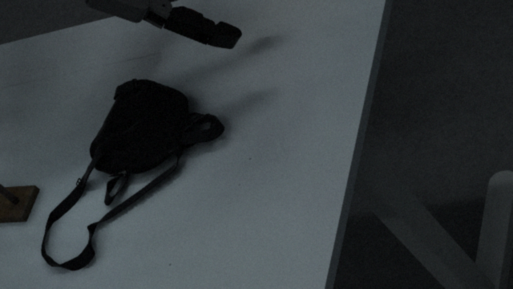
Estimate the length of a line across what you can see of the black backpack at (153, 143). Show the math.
Physical size ≈ 18.8 cm
Opposite edges: (136, 174), (182, 93)
Size in the image = √((182 - 136)² + (174 - 93)²) = 93 px
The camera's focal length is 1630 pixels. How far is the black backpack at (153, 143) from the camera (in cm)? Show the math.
Distance = focal length × physical size / size in the image = 1630 × 18.8 / 93 = 329.5 cm
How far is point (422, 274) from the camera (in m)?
3.72
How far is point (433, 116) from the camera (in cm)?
397.9
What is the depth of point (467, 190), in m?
3.78
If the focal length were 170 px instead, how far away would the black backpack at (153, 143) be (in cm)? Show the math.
Distance = focal length × physical size / size in the image = 170 × 18.8 / 93 = 34.4 cm
